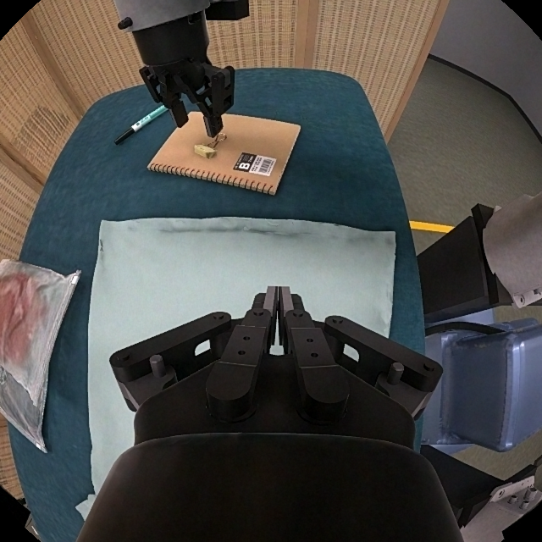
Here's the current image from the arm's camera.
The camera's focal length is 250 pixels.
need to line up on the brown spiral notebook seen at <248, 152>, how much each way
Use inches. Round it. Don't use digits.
Left by two inches and up by five inches.
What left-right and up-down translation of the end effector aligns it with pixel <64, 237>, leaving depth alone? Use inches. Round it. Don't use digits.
Left by fourteen inches and up by one inch.
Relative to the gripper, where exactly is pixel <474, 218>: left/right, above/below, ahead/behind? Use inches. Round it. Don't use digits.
Right by thirteen inches, up by two inches and forward by eight inches.
